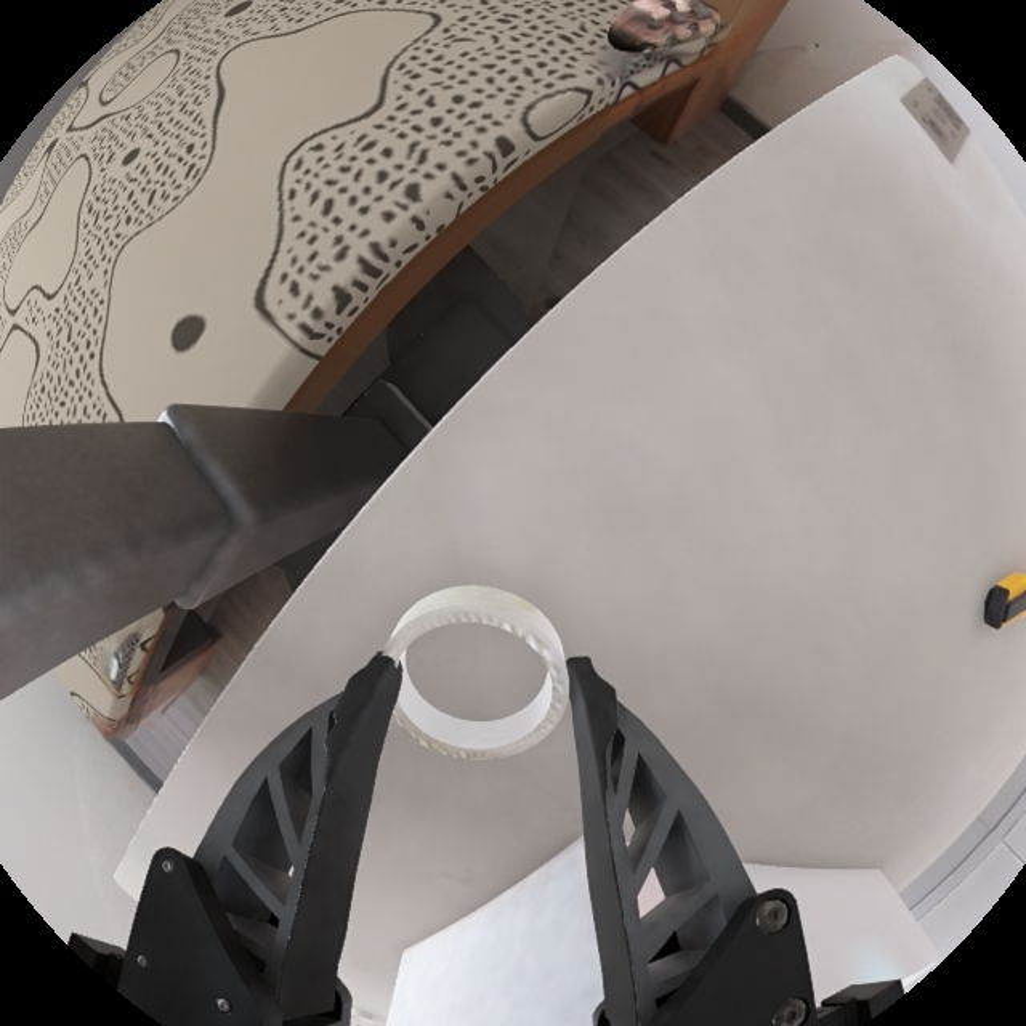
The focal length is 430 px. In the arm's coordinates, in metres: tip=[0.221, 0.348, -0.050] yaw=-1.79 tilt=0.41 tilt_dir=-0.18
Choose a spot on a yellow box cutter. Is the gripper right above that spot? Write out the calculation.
Yellow box cutter: pixel (989, 603)
Spot straight below the gripper: (487, 608)
Gap right in the picture ≈ 0.292 m
Gap up in the picture ≈ -0.019 m
Picture right, in the arm's axes = (cos(yaw), sin(yaw)) = (cos(-1.79), sin(-1.79)) = (-0.217, -0.976)
Picture up, in the arm's axes = (-sin(yaw), cos(yaw)) = (0.976, -0.217)
Move = gap right × picture right + gap up × picture up = 0.292 × (-0.217, -0.976) + (-0.019) × (0.976, -0.217) = (-0.082, -0.281) m
New position = tip + move = (0.221, 0.348) + (-0.082, -0.281) = (0.139, 0.067) m
Length of the move = √((-0.082)² + (-0.281)²) = 0.293 m
Lined up (within 0.02 m)? 0.293 ≥ 0.02, so no
